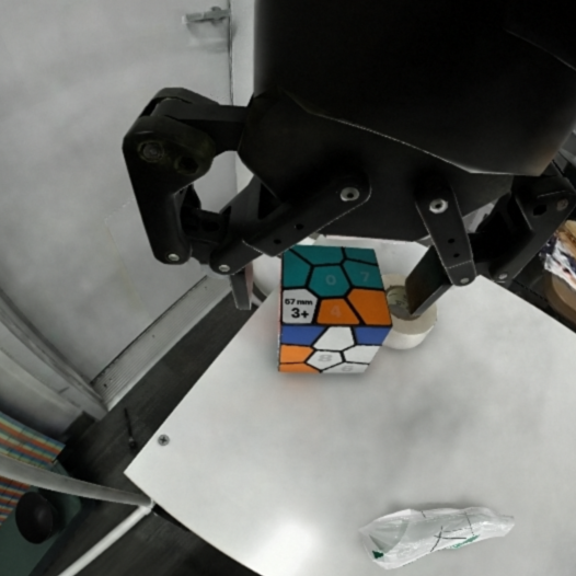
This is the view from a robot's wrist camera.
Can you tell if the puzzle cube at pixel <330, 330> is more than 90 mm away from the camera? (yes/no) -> yes
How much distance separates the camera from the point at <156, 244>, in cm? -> ~9.7 cm
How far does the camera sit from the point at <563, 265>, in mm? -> ~398 mm
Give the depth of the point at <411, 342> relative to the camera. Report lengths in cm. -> ~19.4 cm
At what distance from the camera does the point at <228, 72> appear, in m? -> ~0.780 m
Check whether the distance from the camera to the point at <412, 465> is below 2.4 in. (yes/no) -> no
